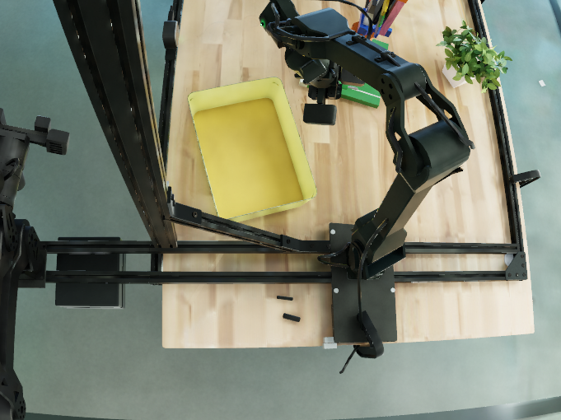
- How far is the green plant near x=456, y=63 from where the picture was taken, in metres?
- roughly 0.918 m
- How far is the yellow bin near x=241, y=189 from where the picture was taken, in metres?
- roughly 0.878 m
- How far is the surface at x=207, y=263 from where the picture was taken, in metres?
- roughly 0.834 m
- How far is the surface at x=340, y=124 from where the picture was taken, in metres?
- roughly 0.950 m
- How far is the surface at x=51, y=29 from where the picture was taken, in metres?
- roughly 1.768 m
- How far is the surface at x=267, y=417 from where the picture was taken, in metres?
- roughly 1.505 m
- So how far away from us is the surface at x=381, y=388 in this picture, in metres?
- roughly 1.594 m
